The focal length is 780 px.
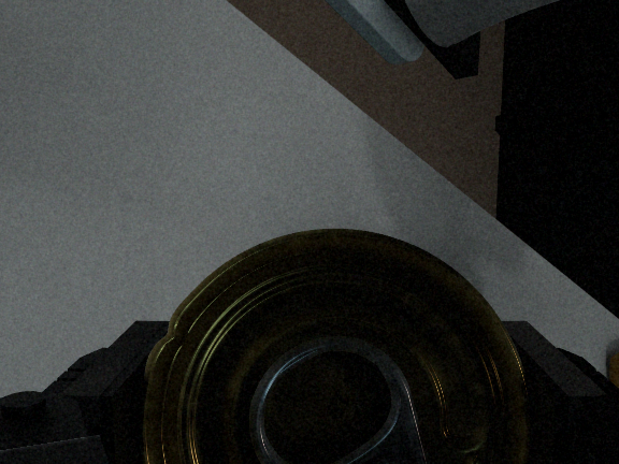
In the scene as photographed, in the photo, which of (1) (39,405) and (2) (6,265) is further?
(2) (6,265)

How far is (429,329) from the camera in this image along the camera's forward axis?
0.109m

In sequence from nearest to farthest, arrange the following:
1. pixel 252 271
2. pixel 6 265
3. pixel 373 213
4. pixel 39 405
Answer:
pixel 39 405 → pixel 252 271 → pixel 6 265 → pixel 373 213

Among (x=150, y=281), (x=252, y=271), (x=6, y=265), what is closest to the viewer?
(x=252, y=271)

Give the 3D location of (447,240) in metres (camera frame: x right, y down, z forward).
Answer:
(0.107, 0.006, 0.600)

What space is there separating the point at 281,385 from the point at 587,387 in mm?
41

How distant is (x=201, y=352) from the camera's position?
0.109 meters

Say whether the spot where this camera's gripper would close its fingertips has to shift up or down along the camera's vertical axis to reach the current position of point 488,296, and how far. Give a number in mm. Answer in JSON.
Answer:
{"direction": "down", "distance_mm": 30}

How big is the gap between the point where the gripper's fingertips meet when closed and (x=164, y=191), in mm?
240

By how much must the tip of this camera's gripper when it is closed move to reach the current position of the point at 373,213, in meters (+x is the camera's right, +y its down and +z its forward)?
(0.038, -0.038, 0.379)

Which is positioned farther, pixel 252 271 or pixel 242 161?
pixel 242 161

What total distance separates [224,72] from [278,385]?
30.9 centimetres

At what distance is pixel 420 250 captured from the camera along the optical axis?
106 millimetres

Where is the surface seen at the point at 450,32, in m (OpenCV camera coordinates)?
(0.104, -0.147, 0.573)

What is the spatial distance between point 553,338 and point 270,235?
47.3cm

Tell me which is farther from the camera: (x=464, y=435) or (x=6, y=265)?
(x=6, y=265)

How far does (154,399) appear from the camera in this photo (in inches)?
4.15

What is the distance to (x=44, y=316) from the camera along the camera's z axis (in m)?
0.300

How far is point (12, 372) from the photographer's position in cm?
28.7

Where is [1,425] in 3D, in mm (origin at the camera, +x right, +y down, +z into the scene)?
(-33, 21, 85)

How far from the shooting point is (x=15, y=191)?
29.4cm

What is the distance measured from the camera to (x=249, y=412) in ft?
0.344

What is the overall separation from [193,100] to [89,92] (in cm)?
6.3

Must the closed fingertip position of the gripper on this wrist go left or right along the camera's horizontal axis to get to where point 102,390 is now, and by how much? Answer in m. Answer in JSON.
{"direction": "left", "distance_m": 0.030}

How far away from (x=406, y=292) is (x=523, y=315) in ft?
2.123

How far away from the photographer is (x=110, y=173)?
1.087 ft

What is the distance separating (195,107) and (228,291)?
280 millimetres
